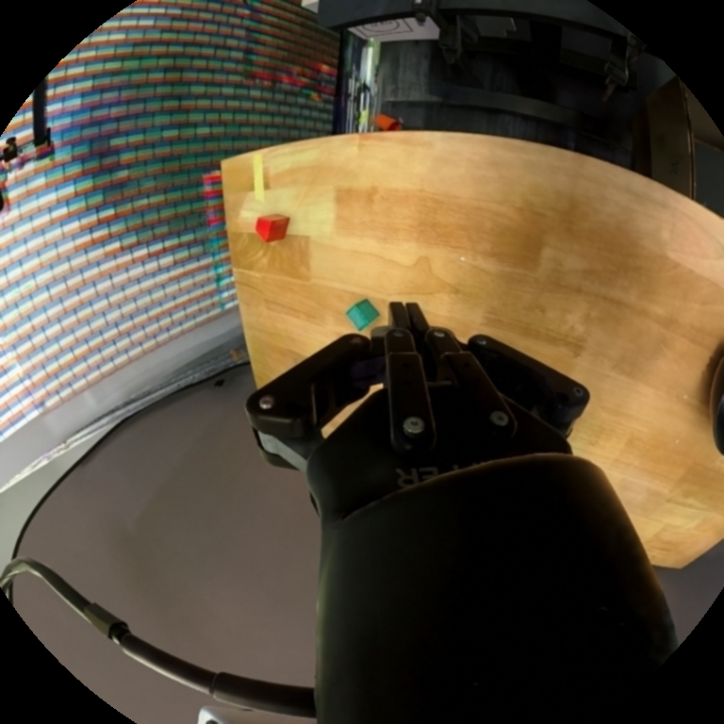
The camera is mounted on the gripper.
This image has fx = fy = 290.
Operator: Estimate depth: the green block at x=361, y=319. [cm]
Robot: 39.5
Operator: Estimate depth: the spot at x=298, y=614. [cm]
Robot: 35.1
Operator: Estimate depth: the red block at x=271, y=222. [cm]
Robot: 38.6
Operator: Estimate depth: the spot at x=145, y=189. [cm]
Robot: 46.2
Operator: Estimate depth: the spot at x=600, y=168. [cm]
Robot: 17.4
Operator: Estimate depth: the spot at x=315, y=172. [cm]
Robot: 34.9
